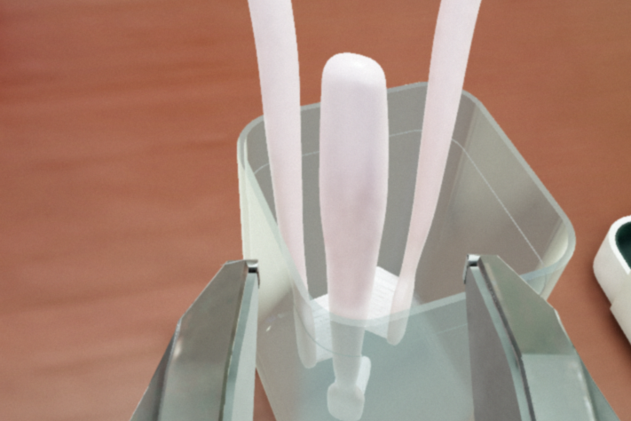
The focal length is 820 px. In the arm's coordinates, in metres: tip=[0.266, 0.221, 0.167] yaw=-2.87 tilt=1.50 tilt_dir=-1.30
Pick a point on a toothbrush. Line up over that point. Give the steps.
Toothbrush: at (356, 202)
Where the gripper would land: below the image
Error right in the image ~ -0.001 m
Error up in the image ~ 0.015 m
Image right, in the arm's axes = (cos(yaw), sin(yaw)) = (cos(-2.87), sin(-2.87)) = (-0.963, -0.268)
Image up, in the arm's axes = (-sin(yaw), cos(yaw)) = (0.268, -0.963)
Move = error right * image right + error up * image up = -0.001 * (-0.963, -0.268) + 0.015 * (0.268, -0.963) = (0.005, -0.014) m
New position = tip + move = (0.266, 0.221) + (0.005, -0.014) = (0.271, 0.207) m
Length of the move = sqrt(0.005**2 + (-0.014)**2) = 0.015 m
Lined up before moving (within 0.02 m)? 0.015 < 0.02, so yes
